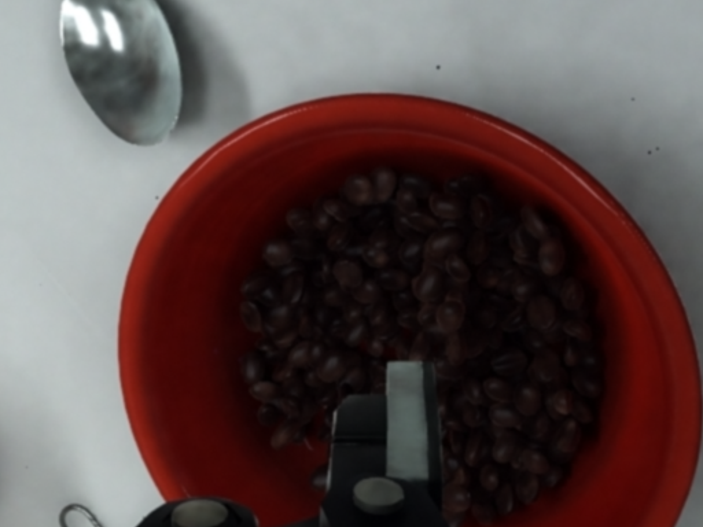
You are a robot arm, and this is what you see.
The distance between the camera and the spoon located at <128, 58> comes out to 0.357 m.
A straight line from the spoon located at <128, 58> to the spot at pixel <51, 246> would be 0.076 m long.
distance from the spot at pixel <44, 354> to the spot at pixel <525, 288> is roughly 0.181 m
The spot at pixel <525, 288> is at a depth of 0.327 m.
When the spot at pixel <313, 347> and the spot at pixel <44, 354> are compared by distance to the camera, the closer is the spot at pixel <313, 347>.
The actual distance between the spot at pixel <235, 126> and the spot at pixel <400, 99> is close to 0.090 m.
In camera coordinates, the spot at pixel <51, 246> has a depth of 0.390 m.
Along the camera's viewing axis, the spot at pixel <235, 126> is 0.356 m out.
